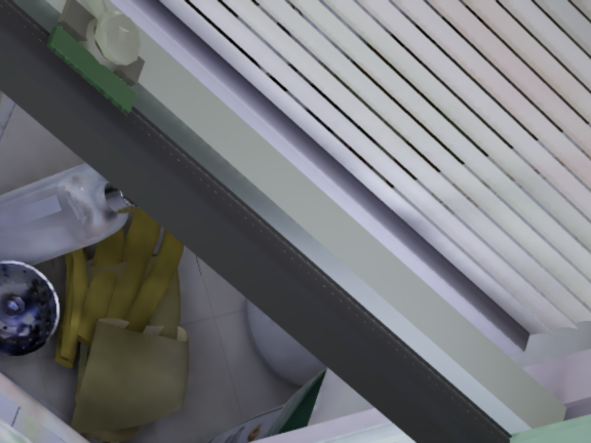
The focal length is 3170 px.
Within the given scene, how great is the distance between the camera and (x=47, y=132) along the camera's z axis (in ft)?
9.084

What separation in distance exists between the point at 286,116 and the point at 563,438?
261 mm

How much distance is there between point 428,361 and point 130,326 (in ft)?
2.558

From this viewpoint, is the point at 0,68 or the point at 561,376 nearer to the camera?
the point at 0,68

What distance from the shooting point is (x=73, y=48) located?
1789 mm

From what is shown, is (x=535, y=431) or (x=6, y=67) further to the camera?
(x=535, y=431)

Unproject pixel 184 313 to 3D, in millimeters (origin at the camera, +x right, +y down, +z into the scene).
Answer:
(-100, 82, 2834)

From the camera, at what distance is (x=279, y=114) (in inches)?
76.78

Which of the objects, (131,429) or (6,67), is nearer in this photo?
(6,67)

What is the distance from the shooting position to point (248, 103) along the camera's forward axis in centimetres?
193.3

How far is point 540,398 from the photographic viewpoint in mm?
2022

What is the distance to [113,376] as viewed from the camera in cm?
269.1

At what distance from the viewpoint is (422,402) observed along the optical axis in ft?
6.361

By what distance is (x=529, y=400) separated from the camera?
79.28 inches

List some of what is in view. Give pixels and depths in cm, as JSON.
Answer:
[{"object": "yellow gloves", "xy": [143, 389], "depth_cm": 270.8}, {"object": "sink strainer", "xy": [12, 291], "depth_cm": 266.3}]

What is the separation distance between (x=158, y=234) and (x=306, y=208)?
875 millimetres

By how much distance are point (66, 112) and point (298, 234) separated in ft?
0.616

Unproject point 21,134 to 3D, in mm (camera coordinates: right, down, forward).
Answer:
(-238, -75, 2746)
